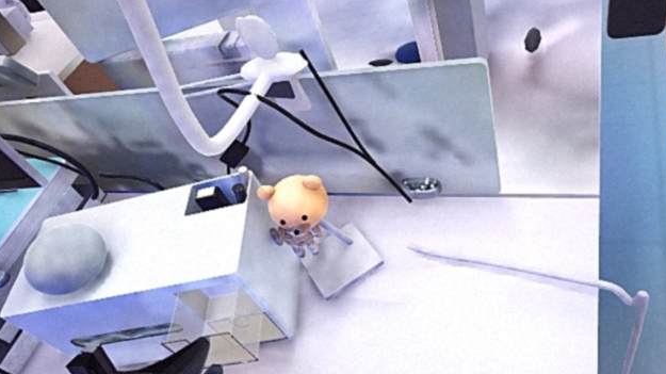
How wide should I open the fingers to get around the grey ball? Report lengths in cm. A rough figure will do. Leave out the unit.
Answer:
7
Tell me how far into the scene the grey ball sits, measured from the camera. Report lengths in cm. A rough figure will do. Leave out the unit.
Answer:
41
